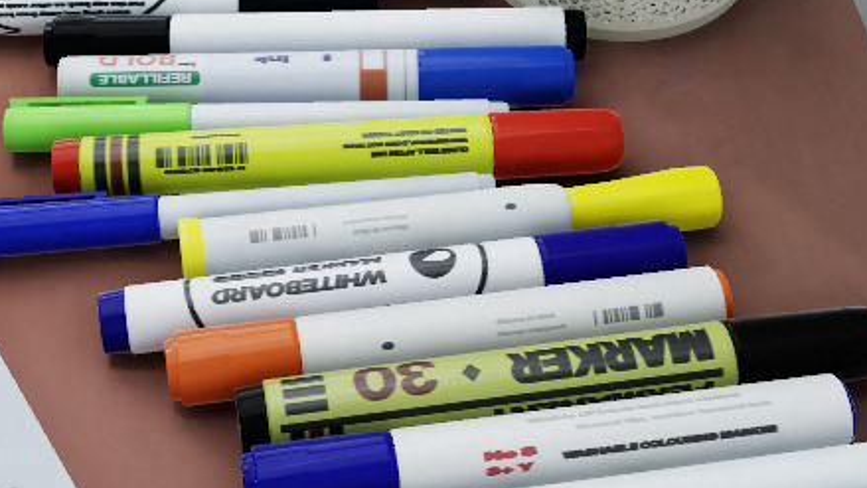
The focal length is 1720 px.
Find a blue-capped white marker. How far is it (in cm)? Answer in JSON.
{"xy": [89, 76], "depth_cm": 46.6}
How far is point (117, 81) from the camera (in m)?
0.466
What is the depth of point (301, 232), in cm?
42.0
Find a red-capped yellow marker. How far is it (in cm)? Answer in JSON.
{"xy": [512, 147], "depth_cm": 43.9}
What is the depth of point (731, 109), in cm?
46.4
